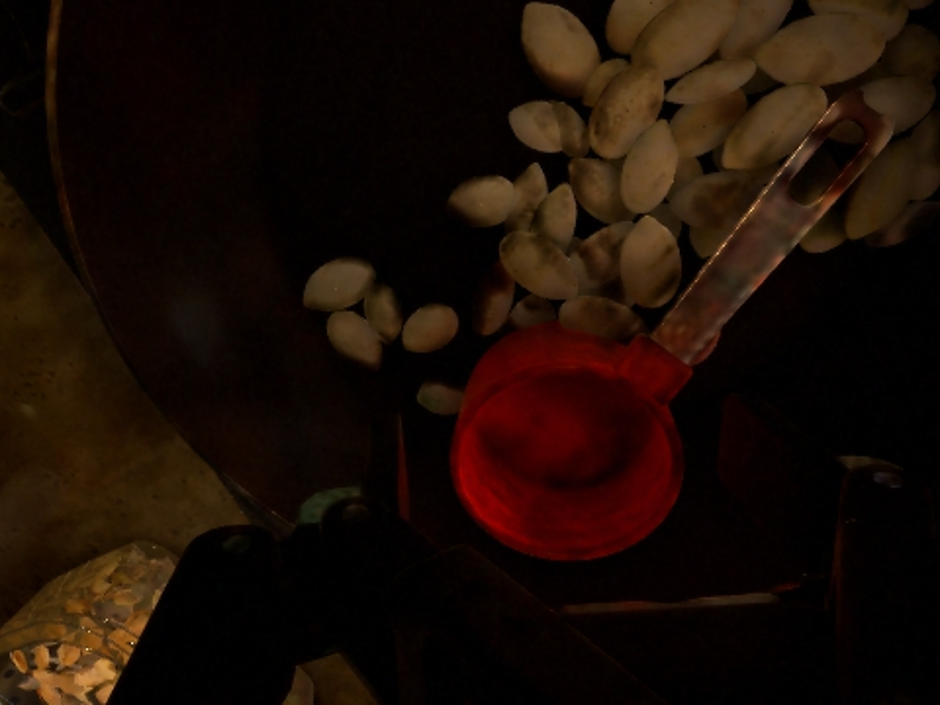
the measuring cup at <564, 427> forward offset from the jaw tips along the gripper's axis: 2.0 cm.
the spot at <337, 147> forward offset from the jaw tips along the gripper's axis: 2.2 cm.
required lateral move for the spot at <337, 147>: Left.
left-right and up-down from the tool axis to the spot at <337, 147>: 5.1 cm left, then 6.3 cm up.
